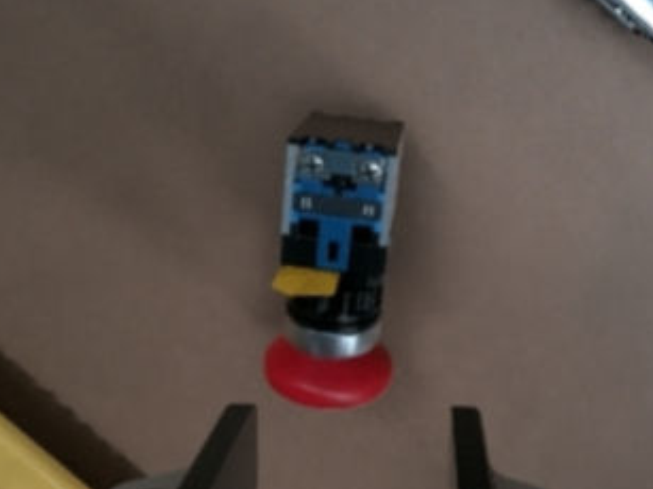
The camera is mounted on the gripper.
The spot at <60, 239> is at a depth of 25.2 cm.
Of the spot at <179, 181> and the spot at <475, 473>, the one nearer the lens is the spot at <475, 473>.
Measured from the camera, the spot at <477, 347> is 24.4 cm away.
Relative to the camera, the spot at <86, 294> sits at a depth of 25.8 cm.
The distance from the camera to the spot at <305, 439> comes out to 26.6 cm.
Looking through the camera, the spot at <634, 377> is about 24.0 cm away.
Measured point to point, the spot at <477, 347> and the spot at <634, 377> are 5.2 cm apart.
